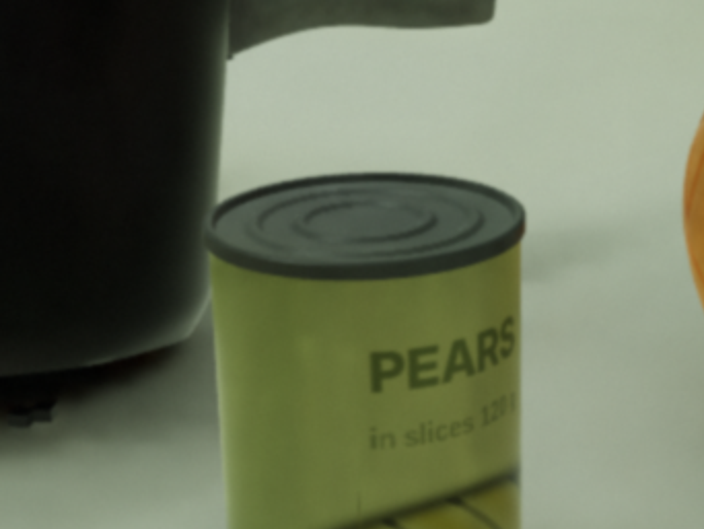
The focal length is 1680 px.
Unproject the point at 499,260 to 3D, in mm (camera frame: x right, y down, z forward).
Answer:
(19, -1, 217)

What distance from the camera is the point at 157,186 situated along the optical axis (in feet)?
1.03

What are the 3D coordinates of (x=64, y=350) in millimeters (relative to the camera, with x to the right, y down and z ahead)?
(-52, 16, 308)

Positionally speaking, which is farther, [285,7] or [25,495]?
[285,7]

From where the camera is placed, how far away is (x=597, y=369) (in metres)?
0.34

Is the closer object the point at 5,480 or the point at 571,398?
the point at 5,480

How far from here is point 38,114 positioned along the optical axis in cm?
29.4

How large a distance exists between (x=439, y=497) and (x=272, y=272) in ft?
0.12

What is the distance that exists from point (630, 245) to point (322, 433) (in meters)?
0.21

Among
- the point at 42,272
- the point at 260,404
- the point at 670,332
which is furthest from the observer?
the point at 670,332

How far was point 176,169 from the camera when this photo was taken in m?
0.32

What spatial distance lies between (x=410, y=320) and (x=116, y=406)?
0.423ft

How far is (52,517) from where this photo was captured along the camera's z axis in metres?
0.28

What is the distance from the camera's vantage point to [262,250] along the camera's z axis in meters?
0.22

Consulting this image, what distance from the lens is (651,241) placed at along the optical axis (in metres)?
0.41

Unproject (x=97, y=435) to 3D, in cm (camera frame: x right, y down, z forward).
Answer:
(-4.7, 3.2, 31.4)

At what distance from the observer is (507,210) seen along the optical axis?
9.07 inches

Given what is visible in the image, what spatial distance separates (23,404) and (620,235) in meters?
0.16

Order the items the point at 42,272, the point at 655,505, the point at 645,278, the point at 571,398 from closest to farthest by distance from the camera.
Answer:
the point at 655,505, the point at 42,272, the point at 571,398, the point at 645,278

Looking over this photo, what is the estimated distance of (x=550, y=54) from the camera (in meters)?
0.62

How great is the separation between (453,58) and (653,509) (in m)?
0.37

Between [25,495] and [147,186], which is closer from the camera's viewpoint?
[25,495]

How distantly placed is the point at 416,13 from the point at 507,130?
0.475ft
